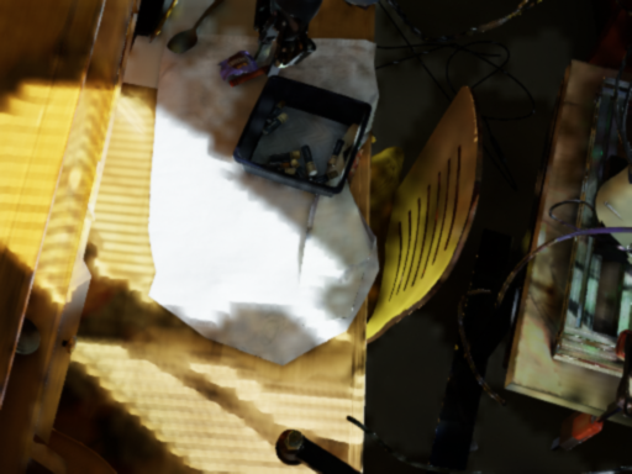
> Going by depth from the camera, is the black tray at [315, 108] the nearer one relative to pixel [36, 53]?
No
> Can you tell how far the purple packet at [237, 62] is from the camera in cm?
122.4 centimetres
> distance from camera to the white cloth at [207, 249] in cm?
108.0 centimetres
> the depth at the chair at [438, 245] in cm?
116.4 centimetres
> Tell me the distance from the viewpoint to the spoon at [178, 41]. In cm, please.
124.9 centimetres
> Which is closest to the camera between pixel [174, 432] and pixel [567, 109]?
Pixel [174, 432]
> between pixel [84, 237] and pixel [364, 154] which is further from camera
Pixel [364, 154]
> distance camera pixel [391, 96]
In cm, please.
220.7 centimetres
